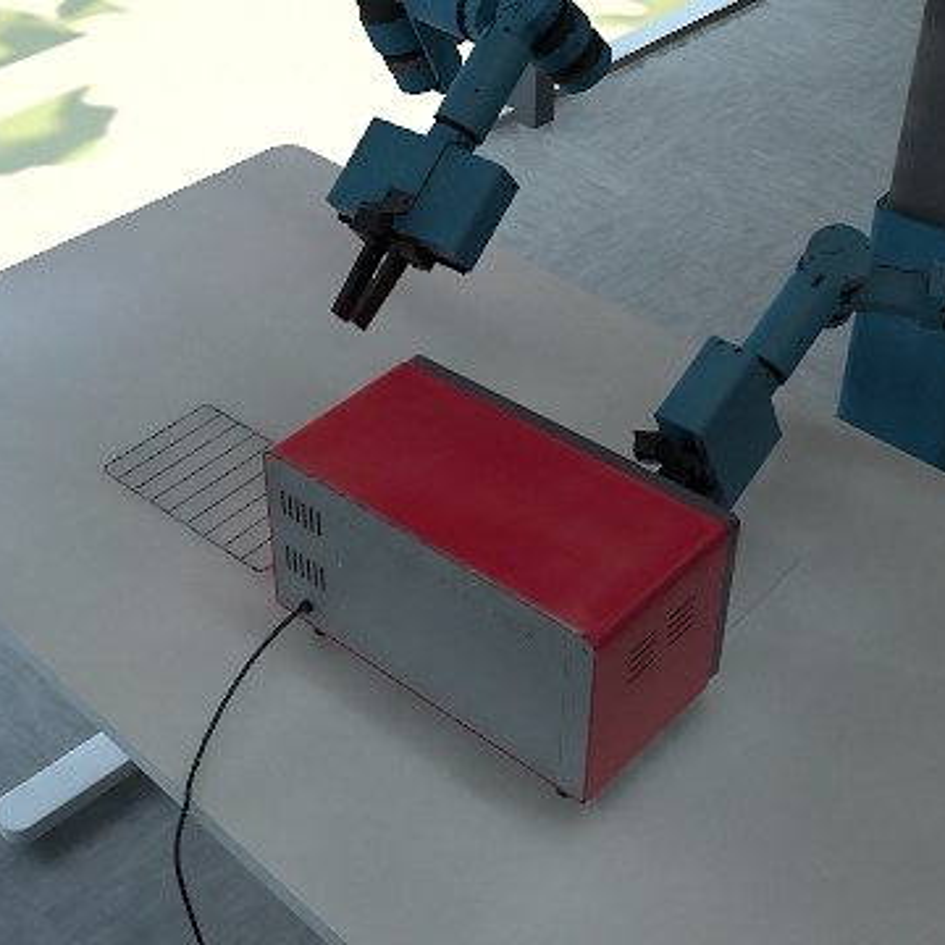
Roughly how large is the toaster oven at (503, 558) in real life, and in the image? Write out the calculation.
True span ≈ 38.1 cm
Endpoints: (302, 425), (703, 691)
Span in pixels = √((703 - 302)² + (691 - 425)²) = 481 px
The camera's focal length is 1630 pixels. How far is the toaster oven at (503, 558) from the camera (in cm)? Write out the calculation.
Distance from the camera = focal length × true span / span in pixels = 1630 × 38.1 / 481 = 129.1 cm
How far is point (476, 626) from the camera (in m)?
1.21
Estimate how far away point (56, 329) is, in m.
1.80
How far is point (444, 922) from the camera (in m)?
1.19
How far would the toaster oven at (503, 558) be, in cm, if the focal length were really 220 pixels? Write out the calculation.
Distance from the camera = focal length × true span / span in pixels = 220 × 38.1 / 481 = 17.4 cm
